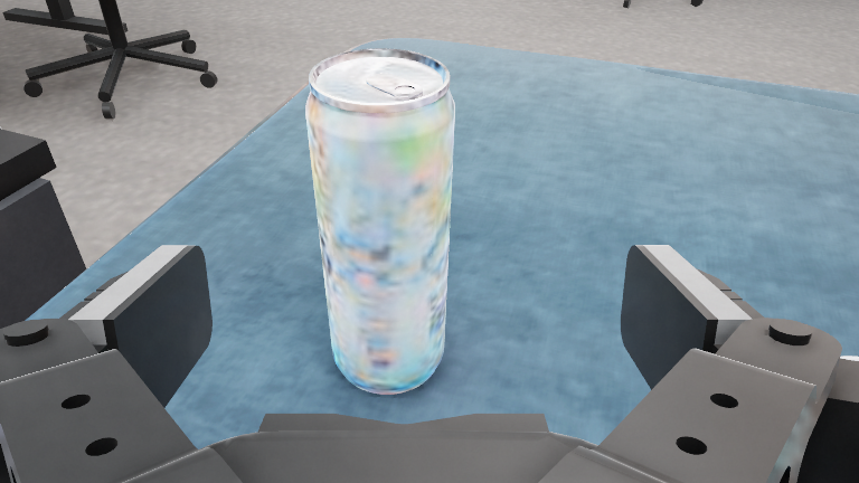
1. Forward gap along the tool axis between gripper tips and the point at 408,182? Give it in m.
0.093 metres.
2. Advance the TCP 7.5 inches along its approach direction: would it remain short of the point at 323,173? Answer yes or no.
No.
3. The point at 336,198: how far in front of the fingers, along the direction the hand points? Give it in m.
0.099 metres.
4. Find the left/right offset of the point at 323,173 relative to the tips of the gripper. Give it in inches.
Left: 1.4 inches.
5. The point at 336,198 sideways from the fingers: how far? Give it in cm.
Left: 3.2 centimetres.
